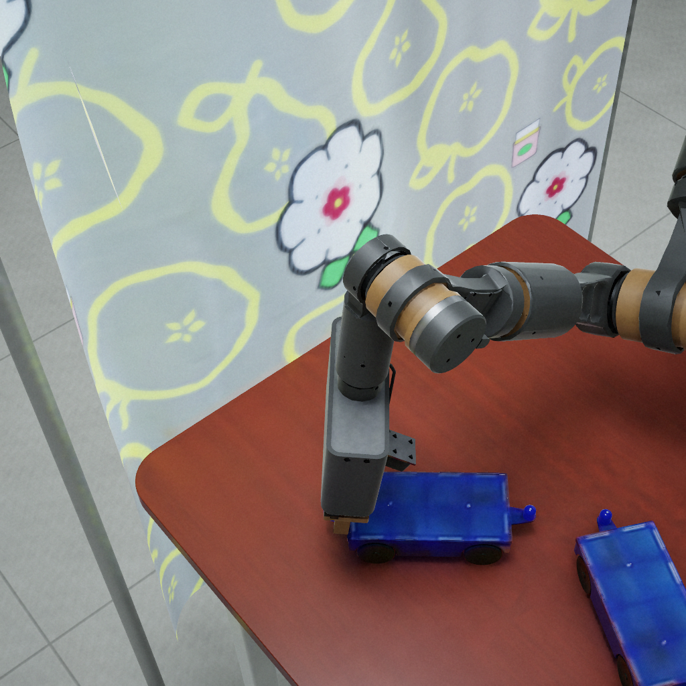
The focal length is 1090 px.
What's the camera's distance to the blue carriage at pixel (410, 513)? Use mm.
about 1005 mm

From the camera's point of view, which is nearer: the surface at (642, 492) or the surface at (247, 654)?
the surface at (642, 492)

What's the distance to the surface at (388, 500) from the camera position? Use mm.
about 1015 mm

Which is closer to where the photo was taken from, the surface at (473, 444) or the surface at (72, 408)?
the surface at (473, 444)

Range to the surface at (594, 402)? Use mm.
about 1135 mm

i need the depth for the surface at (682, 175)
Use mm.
about 991 mm

